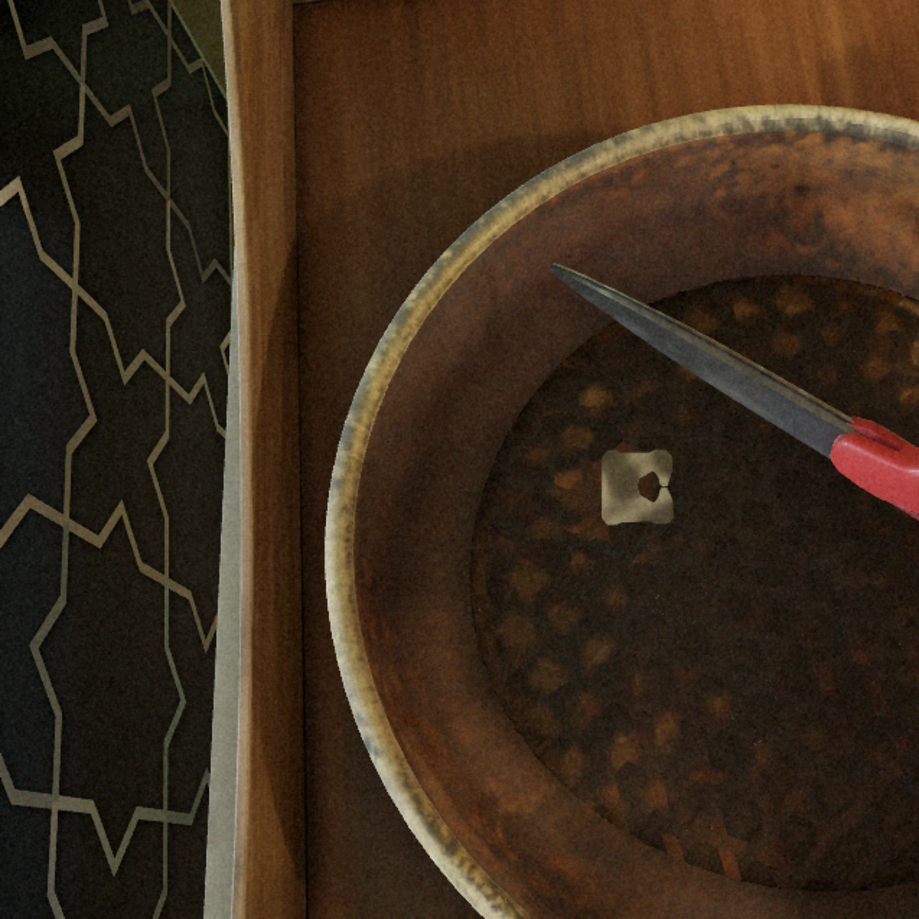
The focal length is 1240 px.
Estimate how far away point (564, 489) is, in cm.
38.0
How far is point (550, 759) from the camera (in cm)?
34.9
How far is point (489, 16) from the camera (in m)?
0.46
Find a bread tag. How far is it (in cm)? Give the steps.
Pixel: (623, 466)
Endpoints: (637, 453), (637, 522)
Apparent size = 522 − 453 = 69 px
True size ≈ 2.1 cm
Distance from the camera = focal length × true size / apparent size = 1240 × 2.1 / 69 = 37.7 cm
